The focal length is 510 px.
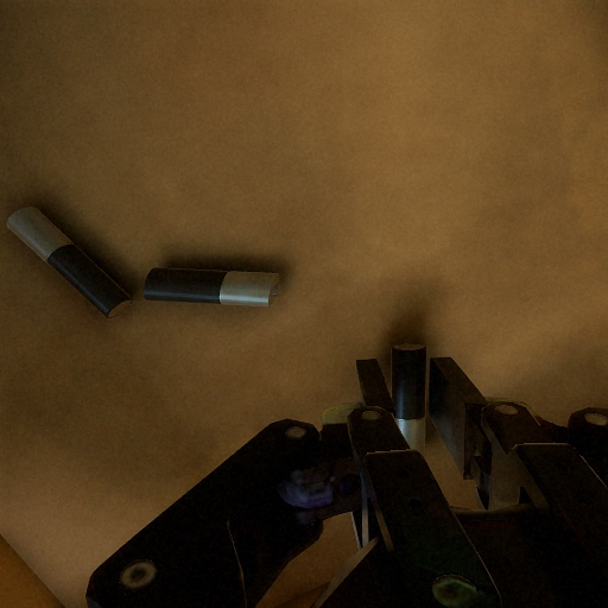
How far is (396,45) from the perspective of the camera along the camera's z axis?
0.153 meters

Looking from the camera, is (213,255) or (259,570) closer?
(259,570)

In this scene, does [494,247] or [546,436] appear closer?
[546,436]

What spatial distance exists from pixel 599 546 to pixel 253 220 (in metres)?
0.127

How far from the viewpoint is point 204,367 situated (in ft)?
0.598

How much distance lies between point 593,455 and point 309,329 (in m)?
0.092

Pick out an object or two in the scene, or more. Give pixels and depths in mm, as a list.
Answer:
- small battery [178, 289]: 164 mm

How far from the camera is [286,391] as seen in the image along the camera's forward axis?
0.605 feet

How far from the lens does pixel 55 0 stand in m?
0.151

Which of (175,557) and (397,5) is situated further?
(397,5)

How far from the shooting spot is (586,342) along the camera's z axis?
178 millimetres

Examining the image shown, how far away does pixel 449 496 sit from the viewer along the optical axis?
19.6 cm

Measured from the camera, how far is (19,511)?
0.655 feet

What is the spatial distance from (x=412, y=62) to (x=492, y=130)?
0.032m

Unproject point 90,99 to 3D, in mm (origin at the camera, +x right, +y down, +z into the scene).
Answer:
(-66, -63, 158)

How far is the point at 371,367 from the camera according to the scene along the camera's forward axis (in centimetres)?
15.9

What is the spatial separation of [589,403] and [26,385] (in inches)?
7.96

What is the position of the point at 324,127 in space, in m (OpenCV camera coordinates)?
(0.006, -0.055, 0.160)
